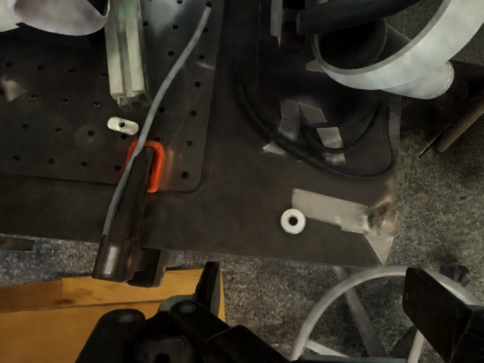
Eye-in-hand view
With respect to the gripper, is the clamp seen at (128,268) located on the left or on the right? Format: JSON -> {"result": "left"}
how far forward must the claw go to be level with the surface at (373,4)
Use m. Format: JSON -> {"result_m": 0.025}
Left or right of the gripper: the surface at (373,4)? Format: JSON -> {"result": "right"}
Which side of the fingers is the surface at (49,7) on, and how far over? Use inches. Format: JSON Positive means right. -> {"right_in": -5.0}
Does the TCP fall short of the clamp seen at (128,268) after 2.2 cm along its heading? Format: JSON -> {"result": true}
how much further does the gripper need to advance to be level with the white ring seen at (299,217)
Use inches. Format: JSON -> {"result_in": 3.7}
